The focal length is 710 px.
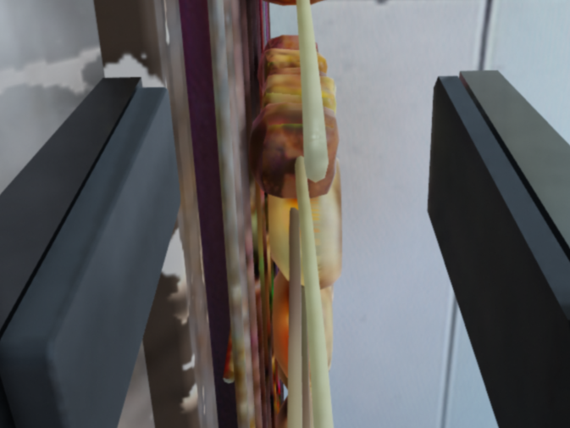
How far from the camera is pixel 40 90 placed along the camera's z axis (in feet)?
0.378

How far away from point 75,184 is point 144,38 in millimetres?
73

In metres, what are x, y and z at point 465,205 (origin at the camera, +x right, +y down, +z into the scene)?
(0.016, -0.001, 0.062)

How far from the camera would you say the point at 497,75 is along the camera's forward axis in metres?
0.074

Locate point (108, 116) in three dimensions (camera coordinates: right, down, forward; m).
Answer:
(-0.016, -0.009, 0.067)

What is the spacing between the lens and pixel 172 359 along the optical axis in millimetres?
152

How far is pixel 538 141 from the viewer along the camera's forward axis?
0.059 metres

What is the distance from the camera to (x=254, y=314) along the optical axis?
19.4cm

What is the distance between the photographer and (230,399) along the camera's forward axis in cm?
44.3

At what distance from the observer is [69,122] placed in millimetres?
66

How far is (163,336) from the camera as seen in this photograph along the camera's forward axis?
14.9 centimetres

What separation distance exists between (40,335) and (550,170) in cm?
3.9

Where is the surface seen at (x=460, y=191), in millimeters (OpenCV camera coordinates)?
(16, -2, 64)

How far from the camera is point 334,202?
0.199 metres
